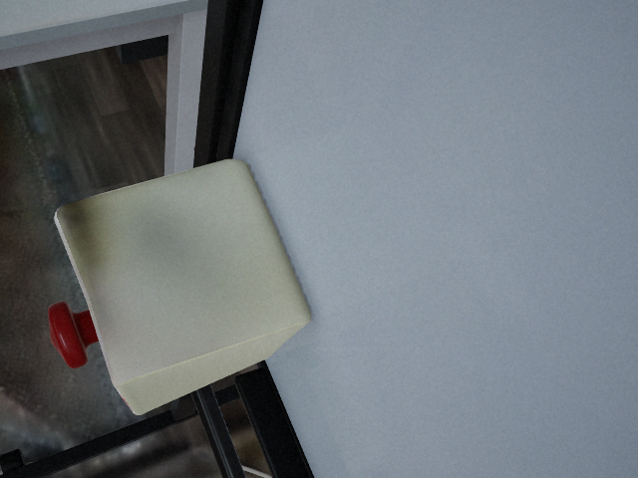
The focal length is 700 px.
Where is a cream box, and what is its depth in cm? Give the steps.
Location: (158, 300)
Edge pixels: (49, 332), (277, 233)
Size in pixels = sqrt((277 - 49)^2 + (332 - 233)^2) = 249 px
Real size ≈ 12.2 cm
Distance from the camera = focal length * real size / size in pixels = 700 * 12.2 / 249 = 34.3 cm
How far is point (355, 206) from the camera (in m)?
0.260
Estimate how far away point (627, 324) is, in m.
0.151
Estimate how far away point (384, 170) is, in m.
0.231
